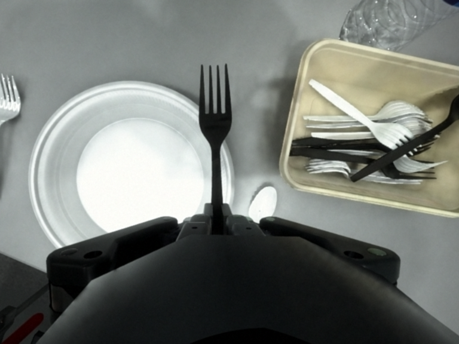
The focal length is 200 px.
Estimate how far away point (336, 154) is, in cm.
23.6
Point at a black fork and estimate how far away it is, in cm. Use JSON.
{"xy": [208, 123], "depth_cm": 16.7}
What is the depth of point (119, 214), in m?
0.250
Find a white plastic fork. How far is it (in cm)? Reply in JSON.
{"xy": [387, 110], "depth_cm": 23.9}
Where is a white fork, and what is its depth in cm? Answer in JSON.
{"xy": [388, 130], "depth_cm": 22.5}
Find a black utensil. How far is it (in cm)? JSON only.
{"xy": [335, 154], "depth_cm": 23.6}
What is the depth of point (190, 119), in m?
0.224
